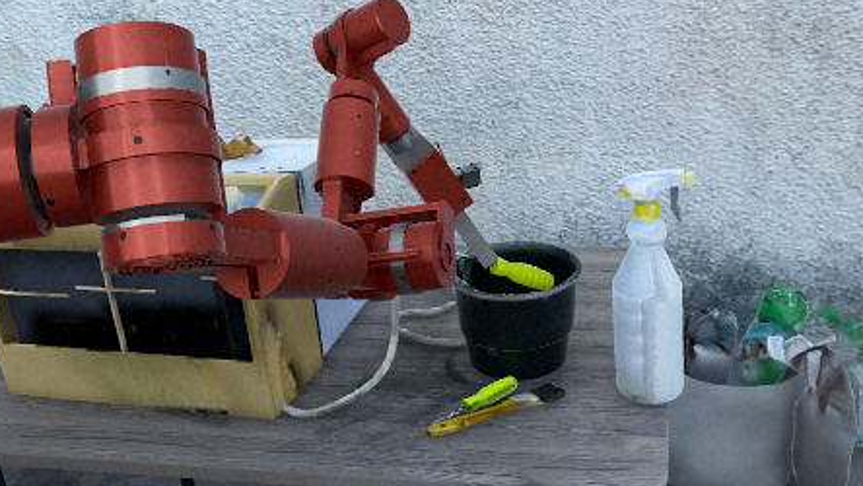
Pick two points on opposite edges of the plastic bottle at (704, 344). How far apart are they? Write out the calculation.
True size ≈ 9.3 cm
Edges: (686, 341), (734, 349)
Size in pixels = √((734 − 686)² + (349 − 341)²) = 49 px
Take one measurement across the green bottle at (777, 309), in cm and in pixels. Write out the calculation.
True size ≈ 9.2 cm
Edges: (760, 303), (806, 320)
Size in pixels = √((806 − 760)² + (320 − 303)²) = 49 px
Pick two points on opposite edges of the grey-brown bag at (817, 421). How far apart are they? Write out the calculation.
True size ≈ 11.2 cm
Edges: (793, 427), (854, 414)
Size in pixels = √((854 − 793)² + (427 − 414)²) = 62 px
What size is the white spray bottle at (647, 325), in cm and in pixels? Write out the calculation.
True size ≈ 22.0 cm
Edges: (645, 219), (650, 404)
Size in pixels = √((650 − 645)² + (404 − 219)²) = 185 px
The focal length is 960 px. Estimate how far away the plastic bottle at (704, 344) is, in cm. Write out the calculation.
Depth = focal length × true size / size in pixels = 960 × 9.3 / 49 = 182.2 cm
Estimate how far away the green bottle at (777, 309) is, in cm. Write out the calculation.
Depth = focal length × true size / size in pixels = 960 × 9.2 / 49 = 180.2 cm
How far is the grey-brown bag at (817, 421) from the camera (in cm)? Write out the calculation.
Depth = focal length × true size / size in pixels = 960 × 11.2 / 62 = 173.4 cm
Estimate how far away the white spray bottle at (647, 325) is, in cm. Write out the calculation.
Depth = focal length × true size / size in pixels = 960 × 22.0 / 185 = 114.2 cm
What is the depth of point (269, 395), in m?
1.153
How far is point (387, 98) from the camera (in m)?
1.051
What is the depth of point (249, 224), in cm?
68.9
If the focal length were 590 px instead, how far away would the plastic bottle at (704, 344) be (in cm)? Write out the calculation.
Depth = focal length × true size / size in pixels = 590 × 9.3 / 49 = 112.0 cm
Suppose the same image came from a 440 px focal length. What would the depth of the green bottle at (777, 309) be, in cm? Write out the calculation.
Depth = focal length × true size / size in pixels = 440 × 9.2 / 49 = 82.6 cm
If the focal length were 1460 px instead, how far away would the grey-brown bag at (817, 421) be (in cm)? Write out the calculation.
Depth = focal length × true size / size in pixels = 1460 × 11.2 / 62 = 263.7 cm
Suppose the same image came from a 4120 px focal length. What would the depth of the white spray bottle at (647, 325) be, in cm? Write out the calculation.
Depth = focal length × true size / size in pixels = 4120 × 22.0 / 185 = 489.9 cm
